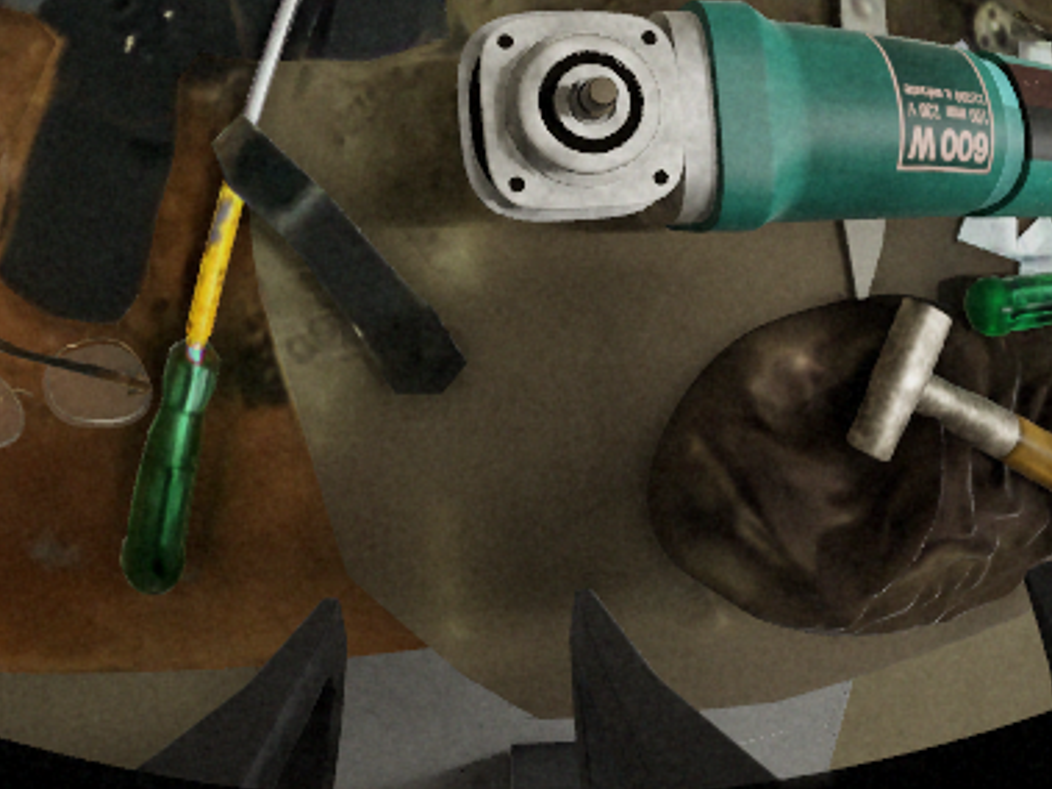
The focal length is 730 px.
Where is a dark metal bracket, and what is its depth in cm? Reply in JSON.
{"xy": [278, 195], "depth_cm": 25.0}
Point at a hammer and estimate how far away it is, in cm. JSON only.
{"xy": [897, 387], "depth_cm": 24.5}
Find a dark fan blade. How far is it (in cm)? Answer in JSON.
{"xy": [51, 195], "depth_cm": 26.1}
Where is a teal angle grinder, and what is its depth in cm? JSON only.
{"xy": [881, 151], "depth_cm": 19.4}
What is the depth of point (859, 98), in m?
0.19
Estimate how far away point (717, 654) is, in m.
0.33
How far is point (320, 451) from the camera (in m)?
0.29
